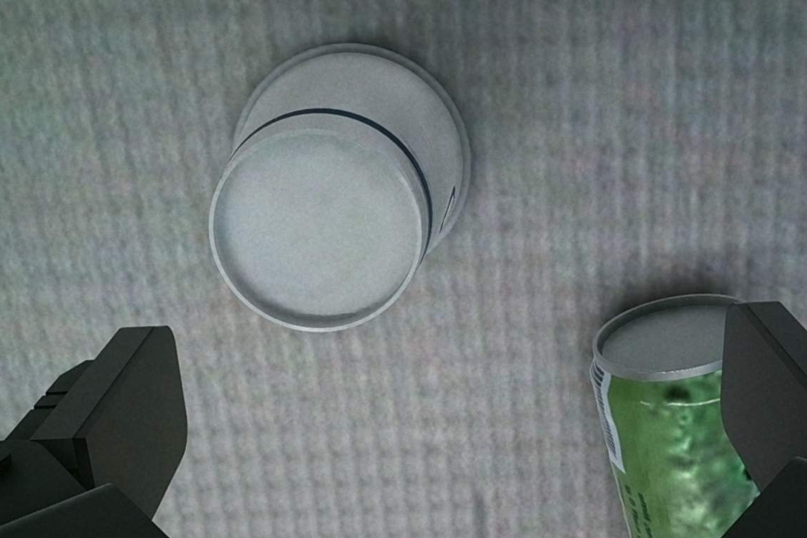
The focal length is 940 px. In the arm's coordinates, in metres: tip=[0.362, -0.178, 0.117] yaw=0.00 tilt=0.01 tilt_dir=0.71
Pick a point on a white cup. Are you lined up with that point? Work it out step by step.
White cup: pixel (346, 149)
Going straight down, the gripper lands at: (442, 192)
Offset right in the image ≈ -0.022 m
Offset up in the image ≈ 0.020 m
Image right, in the arm's axes = (cos(yaw), sin(yaw)) = (cos(0.00), sin(0.00)) = (1.000, 0.000)
Image up, in the arm's axes = (-sin(yaw), cos(yaw)) = (0.000, 1.000)
Move = offset right × image right + offset up × image up = -0.022 × (1.000, 0.000) + 0.020 × (0.000, 1.000) = (-0.022, 0.020) m
New position = tip + move = (0.362, -0.178) + (-0.022, 0.020) = (0.340, -0.158) m
Distance to move = √((-0.022)² + 0.020²) = 0.030 m
Lined up (within 0.02 m)? 0.030 ≥ 0.02, so no
